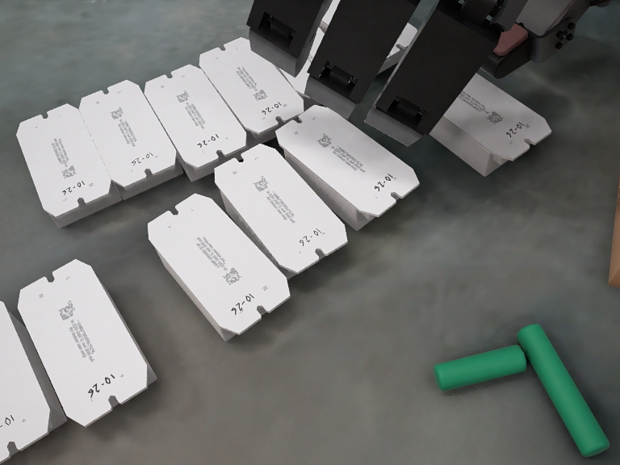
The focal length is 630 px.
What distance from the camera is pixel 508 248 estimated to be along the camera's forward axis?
329mm

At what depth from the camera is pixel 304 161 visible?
1.129 feet

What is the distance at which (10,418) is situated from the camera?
27.3 cm

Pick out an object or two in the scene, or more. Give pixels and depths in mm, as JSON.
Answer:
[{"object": "green cylindrical rod", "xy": [545, 362], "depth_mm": 279}]

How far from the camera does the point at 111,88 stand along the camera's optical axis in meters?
0.393

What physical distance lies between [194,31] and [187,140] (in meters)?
0.135

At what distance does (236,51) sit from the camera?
1.324ft

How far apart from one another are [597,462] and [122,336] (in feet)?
0.708

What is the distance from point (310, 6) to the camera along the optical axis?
10.37 inches

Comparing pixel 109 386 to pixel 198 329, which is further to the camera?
pixel 198 329

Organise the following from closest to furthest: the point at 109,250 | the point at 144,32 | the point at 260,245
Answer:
the point at 260,245 → the point at 109,250 → the point at 144,32

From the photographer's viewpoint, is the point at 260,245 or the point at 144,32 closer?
the point at 260,245

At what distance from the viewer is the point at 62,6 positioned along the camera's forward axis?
0.490 meters

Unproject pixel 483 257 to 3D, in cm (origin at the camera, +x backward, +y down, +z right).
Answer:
(-32.7, 1.3, 9.0)

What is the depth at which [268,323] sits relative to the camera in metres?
0.315

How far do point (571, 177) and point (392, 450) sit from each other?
0.185 m

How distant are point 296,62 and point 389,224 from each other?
0.338ft

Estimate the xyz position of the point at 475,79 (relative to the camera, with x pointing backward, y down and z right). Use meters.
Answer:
(-0.370, -0.090, 0.098)
